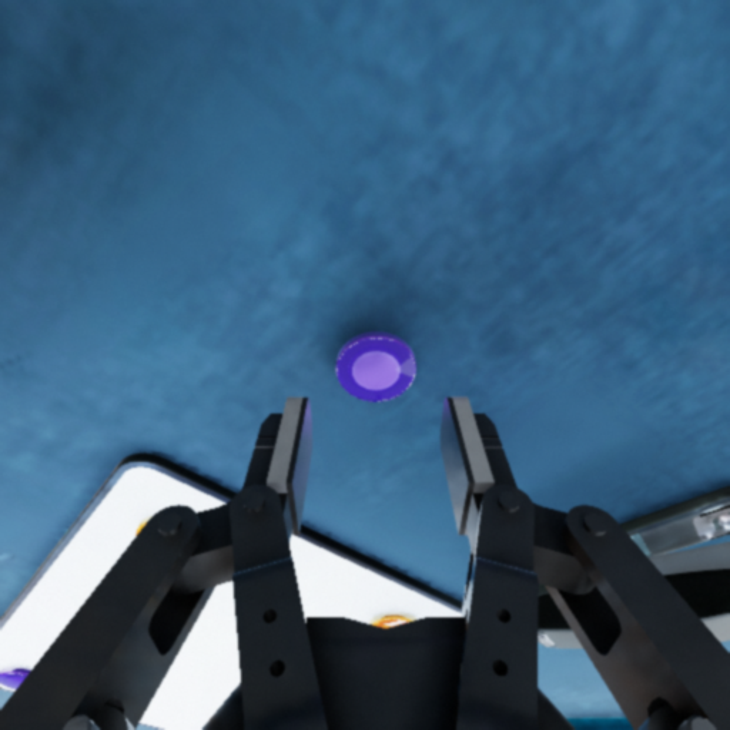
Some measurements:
Relative to the camera, the spot at <432, 551> sits at a depth of 9.9 in.
Relative to the camera, the purple disc at <371, 365> sits at a depth of 6.7 in.
Relative to the camera, the spot at <139, 662> sits at a depth of 3.6 in.
